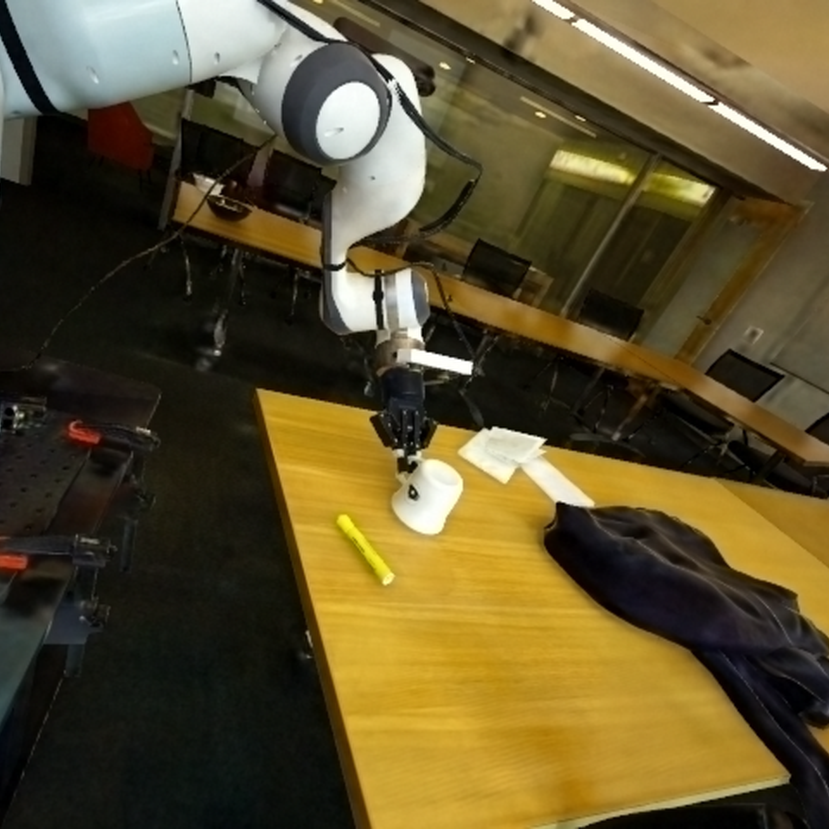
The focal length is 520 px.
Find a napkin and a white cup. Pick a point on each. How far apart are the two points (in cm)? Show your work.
Napkin: pixel (498, 441), depth ≈ 118.8 cm
White cup: pixel (418, 505), depth ≈ 80.6 cm
Difference in the image plane ≈ 25.2 cm
Depth difference = 118.8 - 80.6 = 38.2 cm
Total distance = √(difference in the image plane² + depth difference²) = √(25.2² + 38.2²) = 45.8 cm
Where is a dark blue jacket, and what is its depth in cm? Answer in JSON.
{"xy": [615, 558], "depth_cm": 85.8}
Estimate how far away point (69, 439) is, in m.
0.66
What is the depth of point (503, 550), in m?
0.87
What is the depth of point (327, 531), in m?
0.74
